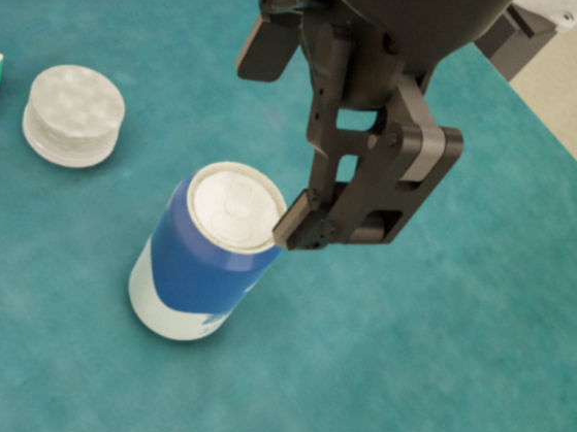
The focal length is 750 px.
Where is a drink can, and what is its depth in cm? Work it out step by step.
Position in the image: (214, 246)
Edge pixels: (156, 224), (259, 279)
Size in pixels = √((259 - 156)² + (279 - 224)²) = 117 px
Actual size ≈ 6.2 cm
Depth = focal length × actual size / size in pixels = 750 × 6.2 / 117 = 39.7 cm
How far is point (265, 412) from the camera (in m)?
0.464
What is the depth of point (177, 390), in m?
0.446
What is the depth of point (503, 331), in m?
0.585
